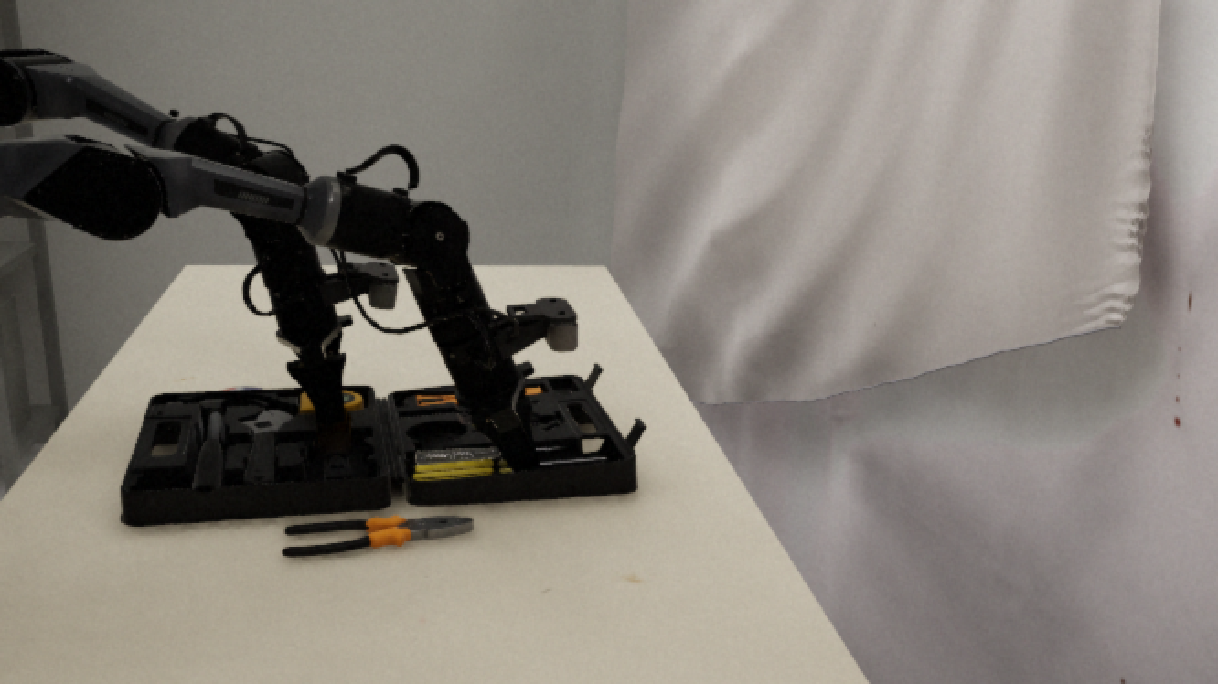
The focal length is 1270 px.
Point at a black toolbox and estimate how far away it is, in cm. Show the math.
Pixel: (306, 478)
Endpoints: (129, 462), (647, 427)
Size in pixels = sqrt((647 - 129)^2 + (462 - 427)^2) = 519 px
True size ≈ 45.8 cm
Depth = focal length * true size / size in pixels = 1270 * 45.8 / 519 = 112.1 cm
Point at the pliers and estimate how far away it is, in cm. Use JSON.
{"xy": [447, 527], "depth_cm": 105.6}
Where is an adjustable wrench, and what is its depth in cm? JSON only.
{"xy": [264, 425], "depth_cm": 123.0}
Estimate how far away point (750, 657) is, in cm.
89.5
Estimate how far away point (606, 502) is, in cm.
115.0
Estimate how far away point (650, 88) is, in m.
2.710
